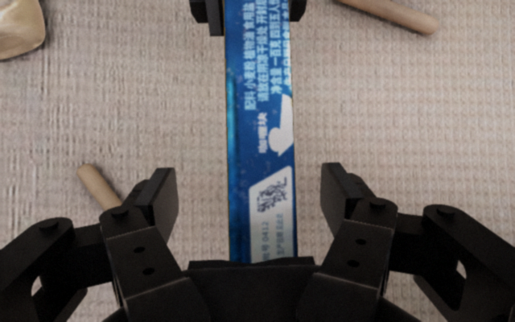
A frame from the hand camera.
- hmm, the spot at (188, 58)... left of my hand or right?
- Looks like left.
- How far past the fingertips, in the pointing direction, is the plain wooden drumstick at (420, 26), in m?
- Still 0.191 metres.
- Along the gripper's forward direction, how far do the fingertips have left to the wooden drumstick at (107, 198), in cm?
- 12.8 centimetres.
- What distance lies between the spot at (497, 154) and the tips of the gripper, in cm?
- My estimate: 27.6 centimetres.
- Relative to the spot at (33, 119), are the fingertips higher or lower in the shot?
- The fingertips are lower in the shot.
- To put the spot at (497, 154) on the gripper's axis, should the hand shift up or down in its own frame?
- To aim directly at the spot at (497, 154), the end effector must shift, in its own frame, down.
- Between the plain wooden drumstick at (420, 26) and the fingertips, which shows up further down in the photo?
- In the photo, the fingertips appear further down.
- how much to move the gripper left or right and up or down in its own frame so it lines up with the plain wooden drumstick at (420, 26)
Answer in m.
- Move 0.154 metres to the right and 0.066 metres up.
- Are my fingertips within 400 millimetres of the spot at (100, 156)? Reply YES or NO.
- YES
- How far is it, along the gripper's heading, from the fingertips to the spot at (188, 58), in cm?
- I'd say 19.4 centimetres.
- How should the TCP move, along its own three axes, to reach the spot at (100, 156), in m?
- The fingertips will meet the spot at (100, 156) after a gripper-frame move of 0.128 metres to the left, 0.041 metres down and 0.157 metres forward.
